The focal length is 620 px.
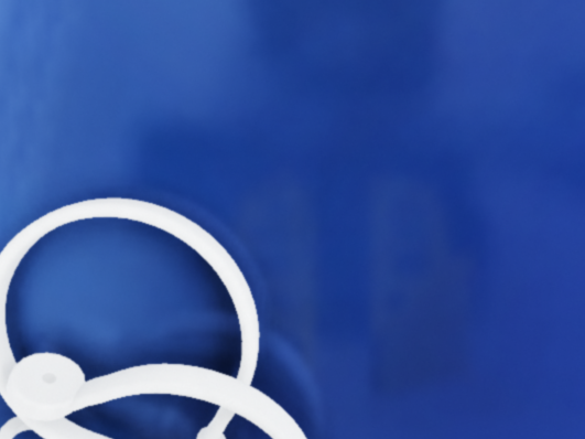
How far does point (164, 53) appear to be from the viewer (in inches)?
3.73

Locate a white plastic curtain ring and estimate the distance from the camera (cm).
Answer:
[39,392], 9.9 cm

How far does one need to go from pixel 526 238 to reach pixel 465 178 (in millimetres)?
14

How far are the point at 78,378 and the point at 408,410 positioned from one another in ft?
0.19

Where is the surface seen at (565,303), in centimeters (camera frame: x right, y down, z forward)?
(4.5, 1.4, 10.1)

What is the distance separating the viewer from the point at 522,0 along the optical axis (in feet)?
0.29

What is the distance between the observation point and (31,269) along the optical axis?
0.11 m

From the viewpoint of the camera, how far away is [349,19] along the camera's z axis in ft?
0.30

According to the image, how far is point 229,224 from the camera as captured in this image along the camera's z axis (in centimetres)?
10.2

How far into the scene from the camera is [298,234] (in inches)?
3.98

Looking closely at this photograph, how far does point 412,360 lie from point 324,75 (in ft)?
0.16

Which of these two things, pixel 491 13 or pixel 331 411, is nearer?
pixel 491 13

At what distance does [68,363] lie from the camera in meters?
0.11

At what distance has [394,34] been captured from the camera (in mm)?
91

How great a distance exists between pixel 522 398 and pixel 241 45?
7.5 centimetres

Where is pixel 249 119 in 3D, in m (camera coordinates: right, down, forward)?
(-0.007, -0.015, 0.097)
